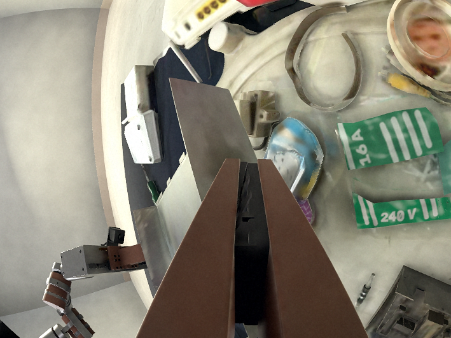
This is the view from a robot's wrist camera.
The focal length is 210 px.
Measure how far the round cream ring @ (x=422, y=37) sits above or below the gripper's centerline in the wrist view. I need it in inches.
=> Viewed through the wrist-mounted camera, the round cream ring @ (x=422, y=37) is displaced vertically from the gripper's boresight by 3.4 inches up.
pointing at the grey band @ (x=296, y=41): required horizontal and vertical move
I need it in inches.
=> To center the grey band @ (x=296, y=41) on the tool axis, the gripper moves 1.8 inches to the right and 3.3 inches up.
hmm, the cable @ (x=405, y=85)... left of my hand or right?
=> The cable @ (x=405, y=85) lies to the gripper's right.
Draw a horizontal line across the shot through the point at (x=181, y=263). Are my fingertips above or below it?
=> The fingertips appear above the point at (x=181, y=263) in the shot.
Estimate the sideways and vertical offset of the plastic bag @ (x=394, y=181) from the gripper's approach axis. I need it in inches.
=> To line the gripper up with the plastic bag @ (x=394, y=181) in its own frame, it should move 4.5 inches to the right and 0.8 inches down.
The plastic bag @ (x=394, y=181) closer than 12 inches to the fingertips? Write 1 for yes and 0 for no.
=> 1
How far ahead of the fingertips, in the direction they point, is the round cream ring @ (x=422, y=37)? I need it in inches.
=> The axial distance from the jaws to the round cream ring @ (x=422, y=37) is 2.0 inches.
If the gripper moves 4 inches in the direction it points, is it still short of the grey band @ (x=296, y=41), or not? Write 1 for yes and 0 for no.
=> 1
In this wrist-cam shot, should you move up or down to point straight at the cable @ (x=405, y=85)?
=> To be aimed dead at the cable @ (x=405, y=85), I should move in my camera view up.
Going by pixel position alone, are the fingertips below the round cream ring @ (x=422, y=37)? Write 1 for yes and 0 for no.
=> 1.
